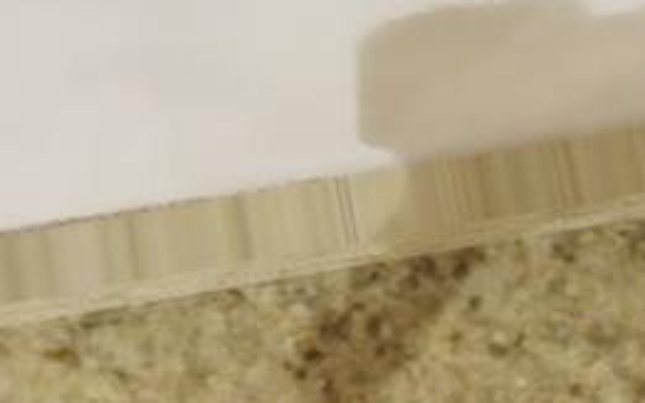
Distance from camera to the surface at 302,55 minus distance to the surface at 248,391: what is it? Approximately -11.6 centimeters.
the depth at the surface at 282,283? Maybe 20.1 centimeters.
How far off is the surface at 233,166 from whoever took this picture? It's about 11.0 centimeters away.
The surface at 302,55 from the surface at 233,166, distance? I'd say 4.2 centimeters.
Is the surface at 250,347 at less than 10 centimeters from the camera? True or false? False
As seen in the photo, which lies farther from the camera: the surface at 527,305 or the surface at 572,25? The surface at 527,305 lies farther out.
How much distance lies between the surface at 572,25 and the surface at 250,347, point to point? My estimate is 14.7 centimeters.
